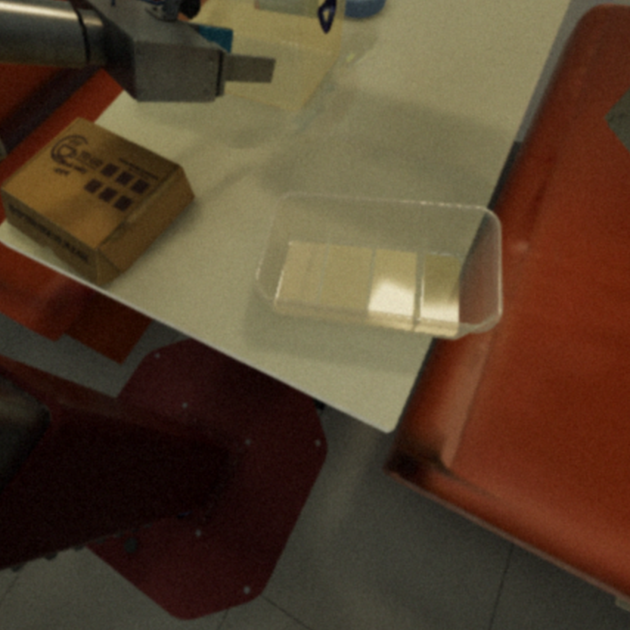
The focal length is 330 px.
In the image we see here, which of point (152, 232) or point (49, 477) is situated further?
point (152, 232)

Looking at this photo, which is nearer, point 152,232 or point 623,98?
point 623,98

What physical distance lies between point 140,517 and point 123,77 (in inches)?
19.49

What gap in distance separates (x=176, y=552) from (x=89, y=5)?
82.8cm

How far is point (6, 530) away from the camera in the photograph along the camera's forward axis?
19.7cm

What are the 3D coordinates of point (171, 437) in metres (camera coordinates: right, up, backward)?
(-0.190, -0.168, -0.402)

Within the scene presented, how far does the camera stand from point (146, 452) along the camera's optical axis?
1.122 ft

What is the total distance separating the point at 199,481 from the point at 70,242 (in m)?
0.45

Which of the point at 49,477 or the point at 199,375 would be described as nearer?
the point at 49,477

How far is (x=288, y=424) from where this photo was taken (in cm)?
72.3

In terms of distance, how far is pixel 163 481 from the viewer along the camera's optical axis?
0.41m

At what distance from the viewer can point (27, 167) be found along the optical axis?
41.5cm

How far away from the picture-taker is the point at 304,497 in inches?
25.79

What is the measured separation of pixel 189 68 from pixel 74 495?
399mm

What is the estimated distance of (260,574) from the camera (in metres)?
0.59

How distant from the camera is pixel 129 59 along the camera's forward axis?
28.5 cm

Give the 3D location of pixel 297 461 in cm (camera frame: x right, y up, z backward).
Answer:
(-4.0, -32.8, -68.8)
